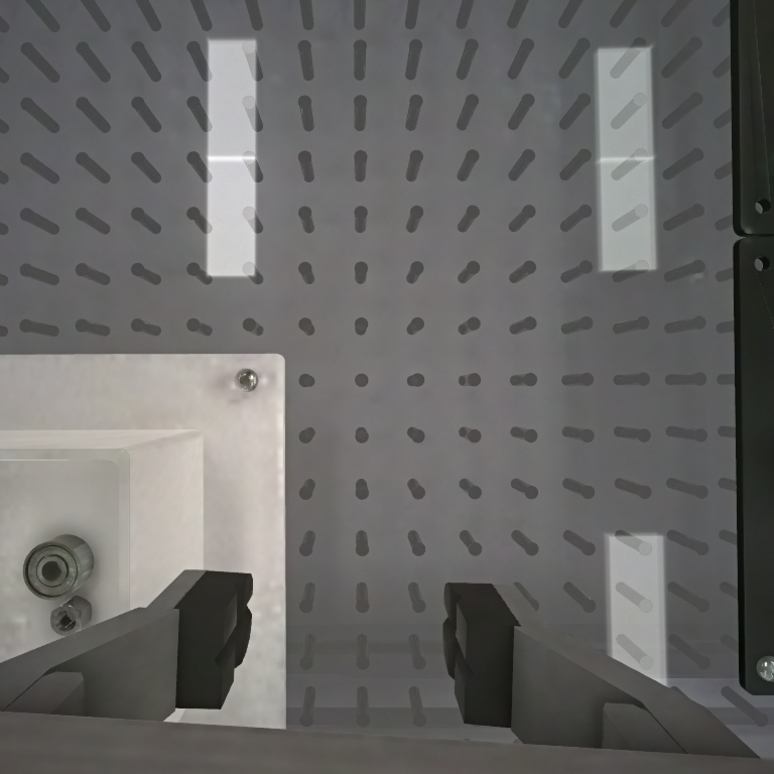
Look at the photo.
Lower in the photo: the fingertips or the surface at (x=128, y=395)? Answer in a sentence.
The fingertips are lower in the photo.
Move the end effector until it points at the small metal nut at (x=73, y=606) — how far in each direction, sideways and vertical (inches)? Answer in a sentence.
4.6 in to the left and 1.5 in down should do it.
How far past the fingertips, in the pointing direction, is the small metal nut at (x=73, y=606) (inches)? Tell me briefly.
Approximately 2.5 in.
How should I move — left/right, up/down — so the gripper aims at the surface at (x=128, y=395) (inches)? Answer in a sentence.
Move 3.9 in to the left and 1.9 in up.
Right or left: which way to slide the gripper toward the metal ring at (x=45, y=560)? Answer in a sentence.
That's left.
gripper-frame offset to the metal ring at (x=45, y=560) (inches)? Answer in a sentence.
Measured from the fingertips in gripper coordinates, the metal ring at (x=45, y=560) lies 5.0 in to the left, 0.8 in down and 2.4 in forward.
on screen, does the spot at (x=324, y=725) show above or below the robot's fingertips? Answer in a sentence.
In the camera image, the spot at (x=324, y=725) is below the robot's fingertips.
